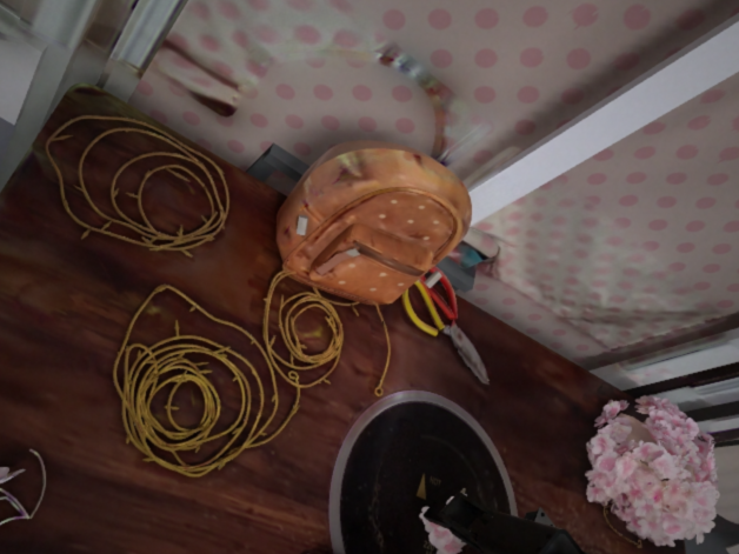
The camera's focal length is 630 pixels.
<question>Depth estimate for the large yellow wire coil @ <146, 428>, please. Report lengths in mm. Answer in a sentence.</question>
<answer>I'd estimate 612 millimetres.</answer>
<question>Depth estimate for the orange backpack @ <388, 213>, please. Report lengths in mm. Answer in a sentence.</question>
<answer>I'd estimate 725 millimetres.</answer>
<question>Depth estimate for the surface at <180, 181>, please. Report lengths in mm. Answer in a sentence.</question>
<answer>I'd estimate 749 millimetres.</answer>
<question>Depth estimate for the surface at <633, 479>, please. Report lengths in mm. Answer in a sentence.</question>
<answer>I'd estimate 972 millimetres.</answer>
<question>Depth estimate for the surface at <414, 411>, please. Report lengths in mm. Answer in a sentence.</question>
<answer>I'd estimate 841 millimetres.</answer>
<question>Depth estimate for the surface at <206, 280>, please. Report lengths in mm. Answer in a sentence.</question>
<answer>I'd estimate 723 millimetres.</answer>
<question>From the camera's point of view, which is nearer: the surface at <467, 512> or the surface at <359, 331>? Tell me briefly.</question>
<answer>The surface at <467, 512>, it seems.</answer>
